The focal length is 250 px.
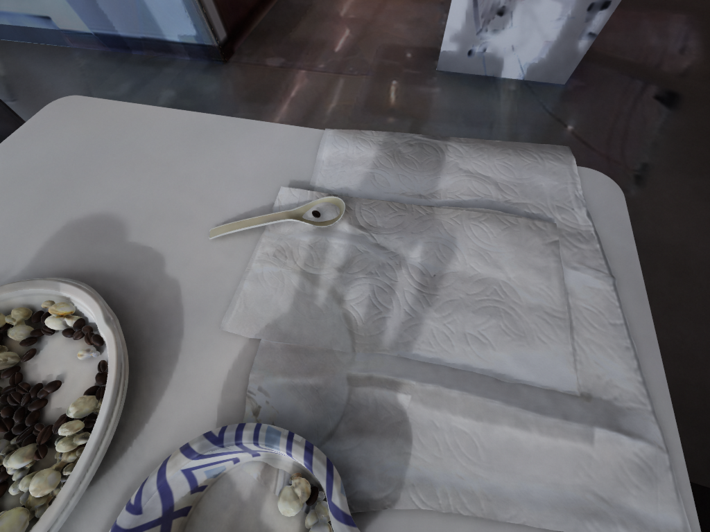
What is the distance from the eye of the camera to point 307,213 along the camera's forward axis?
10.03 inches

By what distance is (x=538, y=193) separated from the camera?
0.840ft

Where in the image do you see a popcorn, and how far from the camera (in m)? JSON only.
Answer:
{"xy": [67, 438], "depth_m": 0.173}

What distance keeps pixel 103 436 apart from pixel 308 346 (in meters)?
0.145

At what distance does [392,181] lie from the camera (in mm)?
272

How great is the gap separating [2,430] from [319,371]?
235 millimetres

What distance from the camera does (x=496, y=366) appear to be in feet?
0.621

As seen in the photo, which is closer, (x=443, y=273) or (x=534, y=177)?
(x=443, y=273)

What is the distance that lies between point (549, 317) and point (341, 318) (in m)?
0.171

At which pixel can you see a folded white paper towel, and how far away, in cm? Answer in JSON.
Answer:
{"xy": [431, 285], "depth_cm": 21.8}

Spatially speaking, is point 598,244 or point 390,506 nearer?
point 390,506

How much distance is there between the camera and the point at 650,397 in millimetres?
177

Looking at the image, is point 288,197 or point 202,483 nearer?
point 202,483

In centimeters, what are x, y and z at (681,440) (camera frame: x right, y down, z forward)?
(99.8, 53.2, 75.3)

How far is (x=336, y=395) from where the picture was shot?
18.3 centimetres

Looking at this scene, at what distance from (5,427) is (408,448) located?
297 mm

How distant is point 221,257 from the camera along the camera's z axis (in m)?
0.244

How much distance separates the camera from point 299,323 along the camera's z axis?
0.210 meters

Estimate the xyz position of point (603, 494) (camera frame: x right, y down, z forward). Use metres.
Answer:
(0.158, 0.145, 0.156)
